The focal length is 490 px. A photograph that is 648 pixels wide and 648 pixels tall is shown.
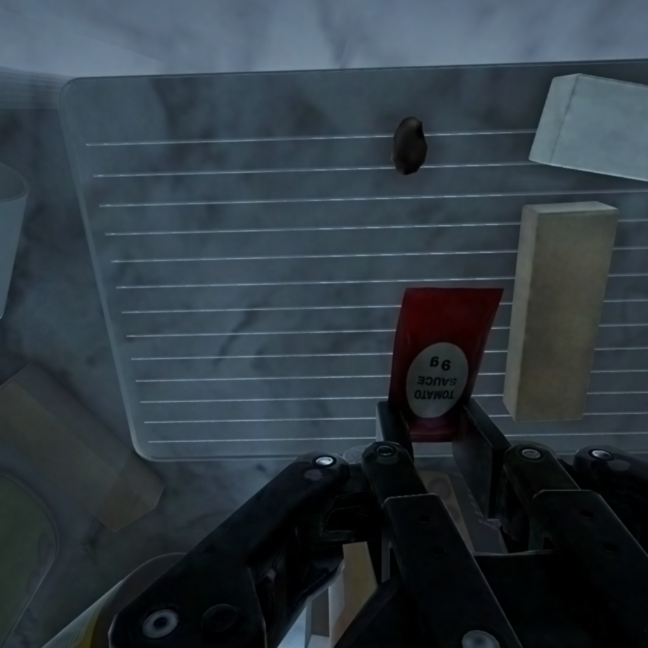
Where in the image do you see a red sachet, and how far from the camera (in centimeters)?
[436,379], 15.1 centimeters

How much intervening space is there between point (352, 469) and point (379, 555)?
0.02 metres

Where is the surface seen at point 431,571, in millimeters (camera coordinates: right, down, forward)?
(17, 39, 78)

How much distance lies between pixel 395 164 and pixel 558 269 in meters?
0.06

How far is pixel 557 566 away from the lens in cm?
8.8

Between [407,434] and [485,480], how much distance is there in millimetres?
24

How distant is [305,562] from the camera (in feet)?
0.39

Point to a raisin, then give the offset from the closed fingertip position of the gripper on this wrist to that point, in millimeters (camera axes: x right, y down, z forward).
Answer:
[406,156], offset (-8, -86, -14)

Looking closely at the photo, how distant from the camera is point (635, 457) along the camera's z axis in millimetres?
116

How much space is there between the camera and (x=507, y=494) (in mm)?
123

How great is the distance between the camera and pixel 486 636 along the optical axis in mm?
65

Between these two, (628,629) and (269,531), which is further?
(269,531)

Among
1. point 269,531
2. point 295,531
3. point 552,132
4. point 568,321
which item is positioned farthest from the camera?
point 568,321

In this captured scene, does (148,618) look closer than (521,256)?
Yes

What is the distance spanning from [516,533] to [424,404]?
0.152ft

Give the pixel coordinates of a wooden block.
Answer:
[559,245]

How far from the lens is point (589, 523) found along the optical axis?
8.8 centimetres

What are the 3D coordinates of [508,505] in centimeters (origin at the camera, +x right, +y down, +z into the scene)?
(4.6, 4.5, 12.3)

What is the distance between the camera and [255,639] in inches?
2.86

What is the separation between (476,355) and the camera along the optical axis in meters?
0.15
